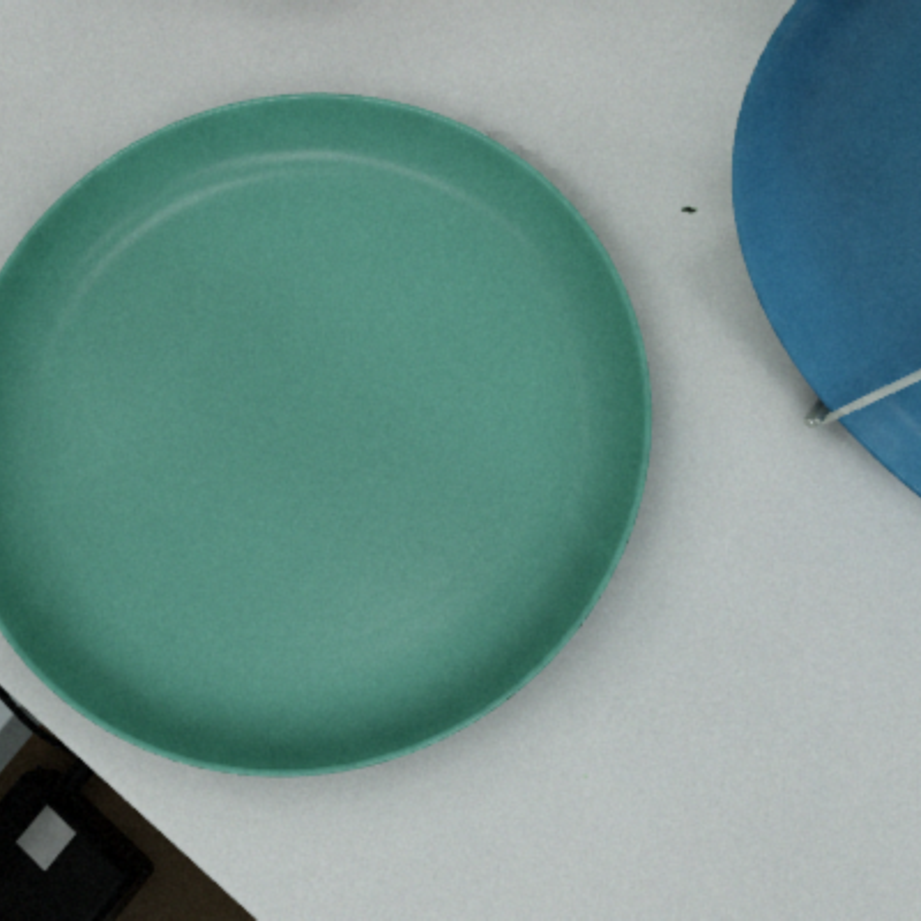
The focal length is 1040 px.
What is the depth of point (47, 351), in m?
0.322
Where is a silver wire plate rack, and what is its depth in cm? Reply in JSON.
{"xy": [811, 417], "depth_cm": 28.9}
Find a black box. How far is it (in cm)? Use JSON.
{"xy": [42, 843], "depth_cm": 44.3}
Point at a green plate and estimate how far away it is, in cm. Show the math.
Pixel: (305, 496)
Edges: (48, 686), (552, 182)
Apparent span = sqrt((552 - 48)^2 + (686 - 182)^2) = 713 px
Physical span ≈ 20.1 cm
Distance = focal length * physical span / apparent span = 1040 * 20.1 / 713 = 29.3 cm
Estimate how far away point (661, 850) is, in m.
0.270
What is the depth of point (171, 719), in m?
0.284
